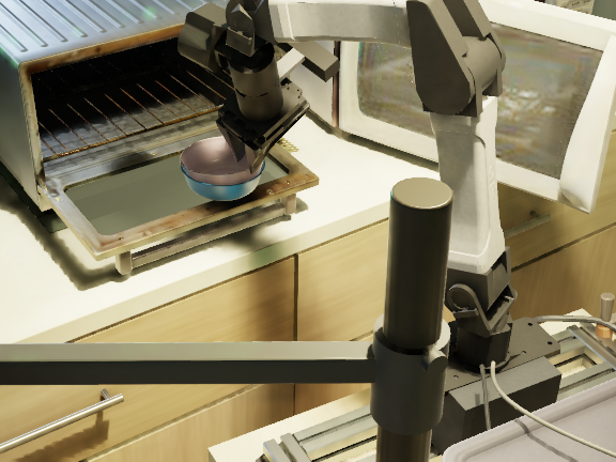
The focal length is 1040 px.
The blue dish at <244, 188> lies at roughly five feet from the camera.
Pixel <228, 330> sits five feet from the camera.
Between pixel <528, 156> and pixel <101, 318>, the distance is two feet.
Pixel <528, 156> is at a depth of five feet.
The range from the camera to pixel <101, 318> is four feet.
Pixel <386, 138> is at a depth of five feet.
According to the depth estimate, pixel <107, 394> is five feet from the camera.
